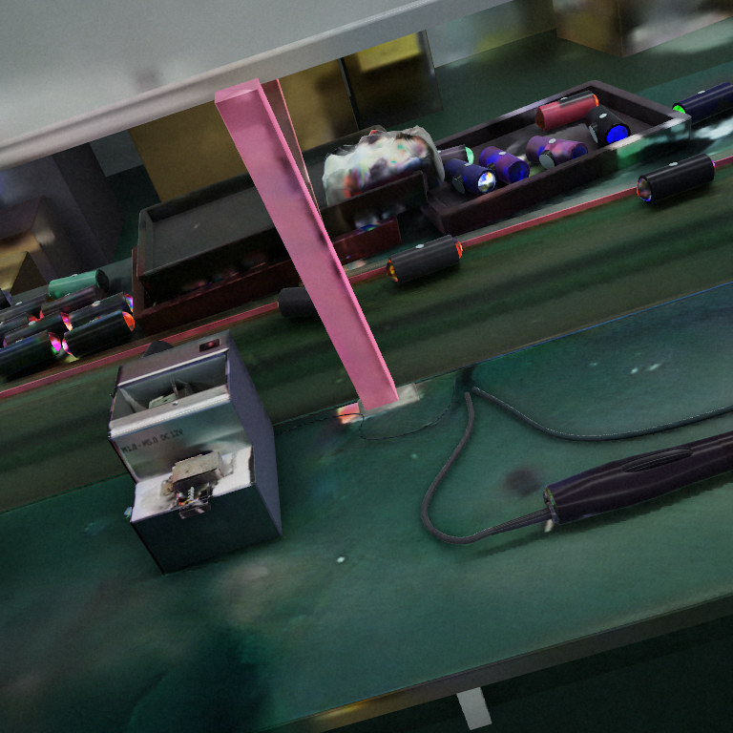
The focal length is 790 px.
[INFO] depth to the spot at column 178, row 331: 123.5 cm
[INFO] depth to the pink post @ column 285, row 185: 77.2 cm
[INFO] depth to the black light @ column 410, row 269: 115.5 cm
